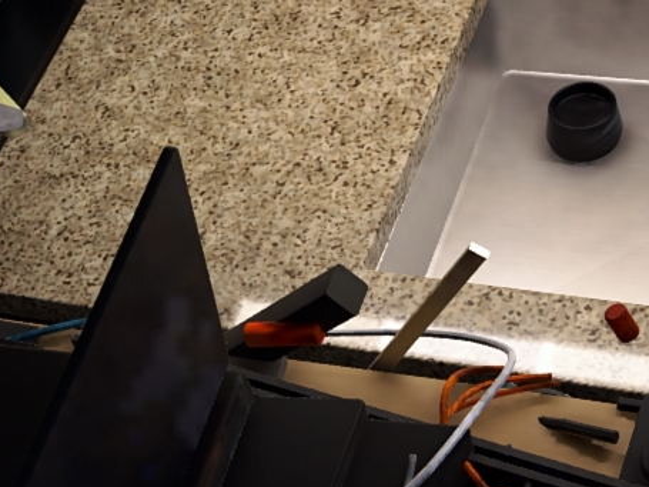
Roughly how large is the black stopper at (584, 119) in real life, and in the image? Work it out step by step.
Real size: about 7.8 cm
Edges: (584, 81), (584, 162)
Size in the image = 162 - 81 = 81 px
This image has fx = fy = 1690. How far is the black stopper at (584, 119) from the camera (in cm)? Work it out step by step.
Depth = focal length * real size / size in the image = 1690 * 7.8 / 81 = 162.7 cm
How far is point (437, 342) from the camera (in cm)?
134.5
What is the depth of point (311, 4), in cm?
161.0
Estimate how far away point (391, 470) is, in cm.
112.7
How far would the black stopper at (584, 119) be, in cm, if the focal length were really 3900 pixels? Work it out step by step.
Depth = focal length * real size / size in the image = 3900 * 7.8 / 81 = 375.6 cm
